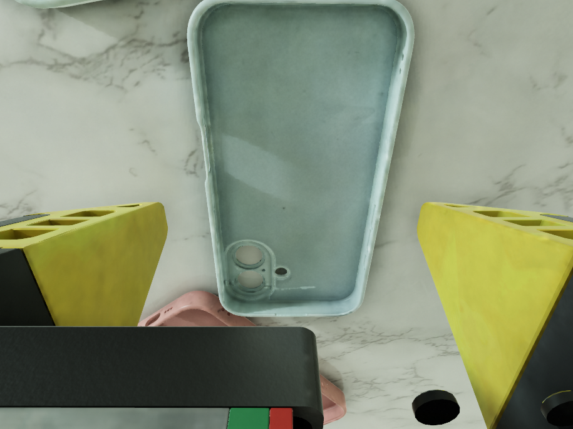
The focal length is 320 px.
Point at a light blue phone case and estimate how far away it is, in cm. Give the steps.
Pixel: (319, 147)
Edges: (204, 155), (392, 155)
Size in the image = 392 − 204 = 188 px
Physical size ≈ 7.6 cm
Depth = focal length × physical size / size in the image = 320 × 7.6 / 188 = 12.9 cm
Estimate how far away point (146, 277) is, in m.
0.105
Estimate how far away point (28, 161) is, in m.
0.139
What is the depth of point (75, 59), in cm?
11.8
